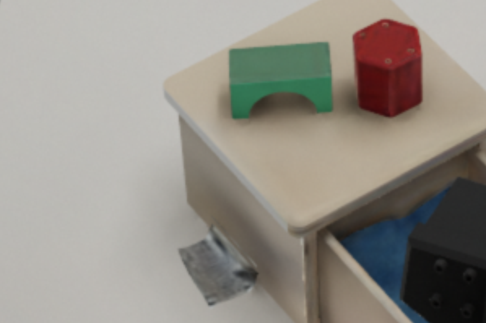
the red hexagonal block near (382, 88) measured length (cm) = 5.7
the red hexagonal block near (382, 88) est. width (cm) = 3.9
